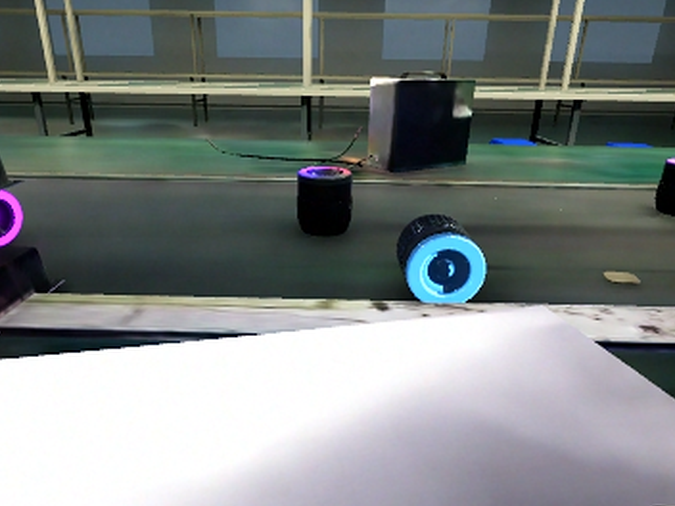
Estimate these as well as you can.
farther from lens, the power supply box or the round loudspeaker near [317, 186] ... The power supply box.
breadth of the round loudspeaker near [317, 186] ... 5.8 centimetres.
